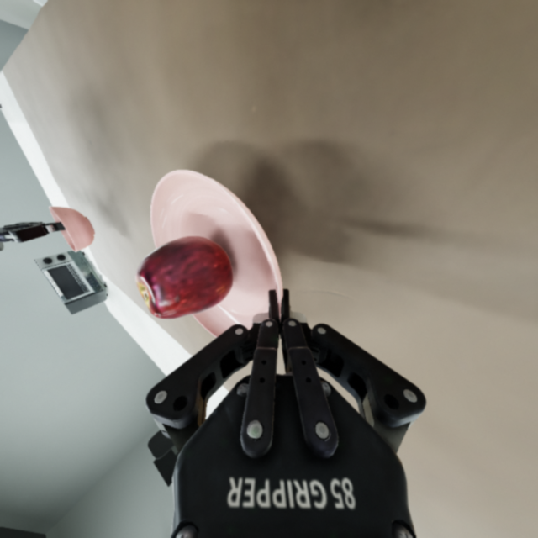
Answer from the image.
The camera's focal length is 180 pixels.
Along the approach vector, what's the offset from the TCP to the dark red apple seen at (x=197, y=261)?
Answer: 0.7 centimetres
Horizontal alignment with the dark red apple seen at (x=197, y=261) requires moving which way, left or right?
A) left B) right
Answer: A) left
